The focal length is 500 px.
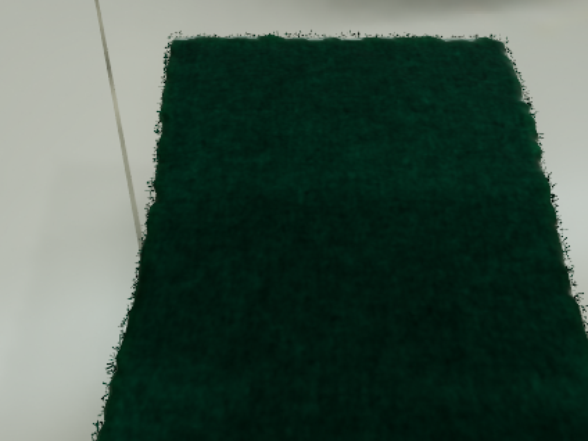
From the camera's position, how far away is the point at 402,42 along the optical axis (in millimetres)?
101

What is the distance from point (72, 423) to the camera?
96mm

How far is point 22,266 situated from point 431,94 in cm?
9.6

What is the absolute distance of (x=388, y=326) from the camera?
6.7 centimetres

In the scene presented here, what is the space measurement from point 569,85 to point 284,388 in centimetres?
15.8

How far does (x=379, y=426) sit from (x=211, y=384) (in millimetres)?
22

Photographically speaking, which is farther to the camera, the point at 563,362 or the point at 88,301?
the point at 88,301

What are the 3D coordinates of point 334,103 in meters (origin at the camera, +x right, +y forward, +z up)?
(0.007, 0.091, 0.021)

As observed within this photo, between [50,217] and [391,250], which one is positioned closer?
[391,250]

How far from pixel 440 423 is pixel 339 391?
0.013 m

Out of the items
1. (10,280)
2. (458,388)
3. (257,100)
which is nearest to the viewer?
(458,388)

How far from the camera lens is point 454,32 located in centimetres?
18.0

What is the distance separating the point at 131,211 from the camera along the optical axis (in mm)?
125

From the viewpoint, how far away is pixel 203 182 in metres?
0.081

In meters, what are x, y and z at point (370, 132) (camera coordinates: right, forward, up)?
(0.013, 0.087, 0.015)

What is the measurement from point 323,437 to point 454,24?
0.547 ft

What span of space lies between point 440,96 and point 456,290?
40 millimetres

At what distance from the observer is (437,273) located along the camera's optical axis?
72mm

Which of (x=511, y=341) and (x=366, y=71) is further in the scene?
(x=366, y=71)

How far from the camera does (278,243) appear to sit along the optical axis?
0.075 meters

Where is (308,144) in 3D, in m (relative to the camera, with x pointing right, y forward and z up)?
(0.003, 0.086, 0.013)

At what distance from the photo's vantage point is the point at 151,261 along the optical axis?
0.240 feet

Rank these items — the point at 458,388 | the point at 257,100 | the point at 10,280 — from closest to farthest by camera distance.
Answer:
the point at 458,388 → the point at 257,100 → the point at 10,280
